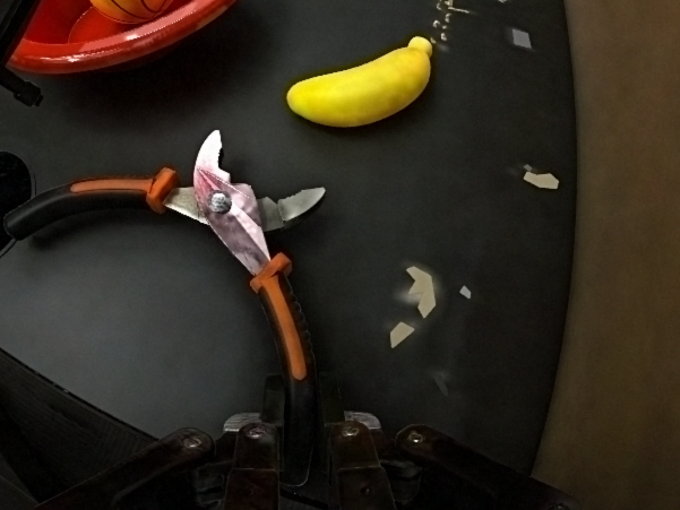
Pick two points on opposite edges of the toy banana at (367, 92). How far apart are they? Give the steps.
Physical span ≈ 3.0 cm
Edges: (357, 66), (378, 120)
Span in pixels = √((378 − 357)² + (120 − 66)²) = 58 px
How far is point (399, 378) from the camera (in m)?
0.170
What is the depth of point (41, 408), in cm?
79.3
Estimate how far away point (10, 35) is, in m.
0.066
